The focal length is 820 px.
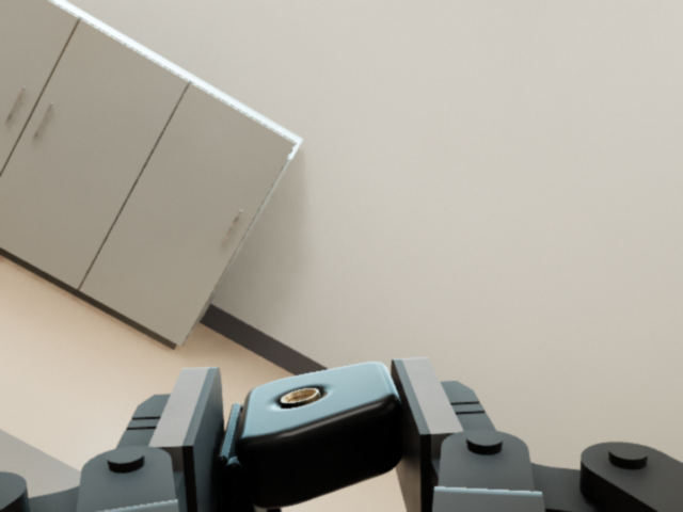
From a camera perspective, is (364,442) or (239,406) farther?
(239,406)

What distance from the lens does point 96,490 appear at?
0.10 meters

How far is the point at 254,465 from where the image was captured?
136mm

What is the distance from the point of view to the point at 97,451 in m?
2.00

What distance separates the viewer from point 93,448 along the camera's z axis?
200.6 centimetres

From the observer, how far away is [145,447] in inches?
4.62

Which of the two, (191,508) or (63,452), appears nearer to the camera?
(191,508)

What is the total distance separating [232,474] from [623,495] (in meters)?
0.06

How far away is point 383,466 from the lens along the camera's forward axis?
14.0 centimetres

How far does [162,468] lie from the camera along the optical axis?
0.11 meters

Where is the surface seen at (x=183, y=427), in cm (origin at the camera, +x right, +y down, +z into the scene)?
(-2.4, 2.6, 12.6)

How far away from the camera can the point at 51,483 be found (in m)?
1.78

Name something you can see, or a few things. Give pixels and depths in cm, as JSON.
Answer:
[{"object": "black phone stand", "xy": [261, 461], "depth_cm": 13.5}]

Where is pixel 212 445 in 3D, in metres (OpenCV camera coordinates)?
(-0.022, 0.033, 0.141)

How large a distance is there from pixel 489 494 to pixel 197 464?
50 mm

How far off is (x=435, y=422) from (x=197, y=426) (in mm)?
37

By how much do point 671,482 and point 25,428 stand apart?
2.02 m
